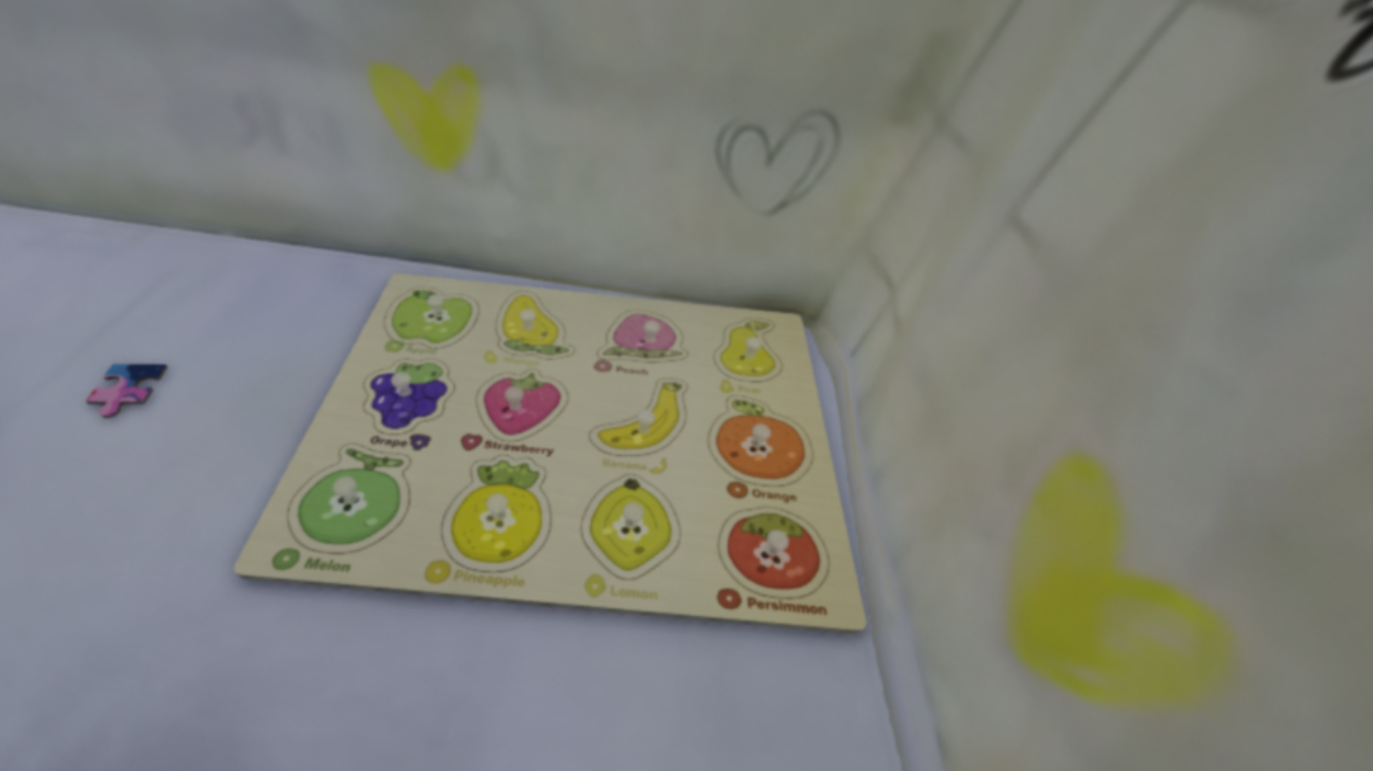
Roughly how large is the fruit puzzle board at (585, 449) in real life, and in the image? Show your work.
Actual size ≈ 30.2 cm
Opposite edges: (310, 425), (834, 472)
Size in pixels = sqrt((834 - 310)^2 + (472 - 425)^2) = 526 px
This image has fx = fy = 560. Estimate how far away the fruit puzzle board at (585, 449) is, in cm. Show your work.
Distance = focal length * actual size / size in pixels = 560 * 30.2 / 526 = 32.2 cm
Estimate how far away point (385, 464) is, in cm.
30.6
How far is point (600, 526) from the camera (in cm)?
29.3
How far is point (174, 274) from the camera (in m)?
0.399
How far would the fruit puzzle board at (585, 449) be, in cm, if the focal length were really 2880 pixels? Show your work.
Distance = focal length * actual size / size in pixels = 2880 * 30.2 / 526 = 165.4 cm
